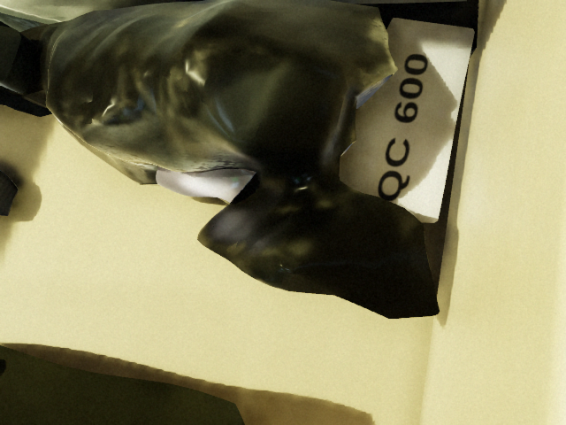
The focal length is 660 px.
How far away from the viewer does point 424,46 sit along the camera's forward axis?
22.6cm

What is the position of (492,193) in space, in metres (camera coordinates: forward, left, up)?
(0.145, -0.046, 0.004)

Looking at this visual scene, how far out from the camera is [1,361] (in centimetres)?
20.2

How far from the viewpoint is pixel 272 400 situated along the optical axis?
0.227m

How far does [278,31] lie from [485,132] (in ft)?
0.205

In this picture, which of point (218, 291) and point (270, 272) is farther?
point (218, 291)

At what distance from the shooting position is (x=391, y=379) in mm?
227

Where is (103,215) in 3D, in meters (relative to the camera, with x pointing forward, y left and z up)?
(0.259, 0.070, -0.001)

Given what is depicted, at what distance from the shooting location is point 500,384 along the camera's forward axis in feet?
0.336

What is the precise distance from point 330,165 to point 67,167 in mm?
127

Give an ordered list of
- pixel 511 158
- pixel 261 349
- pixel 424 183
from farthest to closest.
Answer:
pixel 261 349 > pixel 424 183 > pixel 511 158

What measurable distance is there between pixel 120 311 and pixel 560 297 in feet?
0.628

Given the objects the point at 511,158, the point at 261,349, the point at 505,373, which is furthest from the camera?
the point at 261,349

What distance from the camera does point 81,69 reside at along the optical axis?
19.6 cm

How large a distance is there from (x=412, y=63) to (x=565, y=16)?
12.6cm

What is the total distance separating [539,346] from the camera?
0.083 meters

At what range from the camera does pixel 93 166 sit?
0.877 feet

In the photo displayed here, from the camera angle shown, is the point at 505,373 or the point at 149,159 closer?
the point at 505,373

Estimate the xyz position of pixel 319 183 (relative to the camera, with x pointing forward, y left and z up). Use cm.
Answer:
(18.8, -1.0, 0.8)

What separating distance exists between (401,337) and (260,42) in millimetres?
117

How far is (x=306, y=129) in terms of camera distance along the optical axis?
0.581ft

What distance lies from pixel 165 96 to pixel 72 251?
0.103 metres

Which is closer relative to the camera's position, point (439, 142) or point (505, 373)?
point (505, 373)
